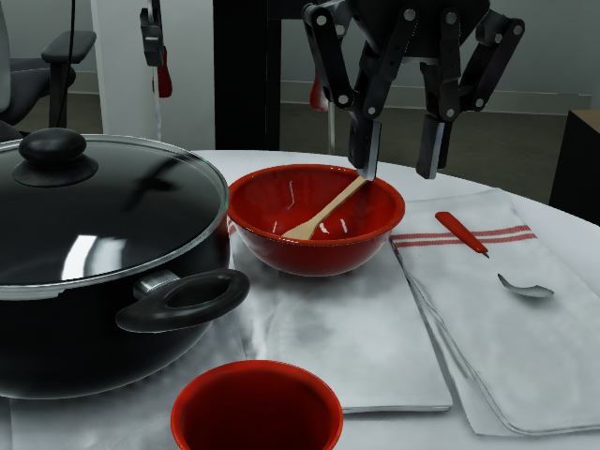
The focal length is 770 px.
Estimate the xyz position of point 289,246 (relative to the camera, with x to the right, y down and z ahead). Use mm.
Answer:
(-9, 17, 620)

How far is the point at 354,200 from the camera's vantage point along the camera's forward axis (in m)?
0.735

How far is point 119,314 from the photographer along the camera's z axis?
447 millimetres

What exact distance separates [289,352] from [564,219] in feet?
1.234

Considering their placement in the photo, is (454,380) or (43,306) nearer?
(43,306)

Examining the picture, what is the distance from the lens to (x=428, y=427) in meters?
0.517

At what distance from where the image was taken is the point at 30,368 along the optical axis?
0.483 meters

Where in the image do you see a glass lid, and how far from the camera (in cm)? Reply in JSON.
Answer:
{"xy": [122, 218], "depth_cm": 50.3}

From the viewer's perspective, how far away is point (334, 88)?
437 millimetres

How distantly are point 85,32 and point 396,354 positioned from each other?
1.616 metres

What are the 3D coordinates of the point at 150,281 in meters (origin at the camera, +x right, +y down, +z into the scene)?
(-0.093, 0.035, 0.478)

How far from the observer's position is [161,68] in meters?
0.967

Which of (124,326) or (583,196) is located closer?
(124,326)

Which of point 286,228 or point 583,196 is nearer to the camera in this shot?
point 286,228

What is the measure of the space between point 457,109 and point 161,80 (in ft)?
1.930

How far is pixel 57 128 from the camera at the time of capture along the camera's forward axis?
0.543 m

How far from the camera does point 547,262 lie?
696mm

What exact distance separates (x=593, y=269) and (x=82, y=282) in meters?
0.472

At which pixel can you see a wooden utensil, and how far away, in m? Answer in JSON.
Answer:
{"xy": [311, 227], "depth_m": 0.703}
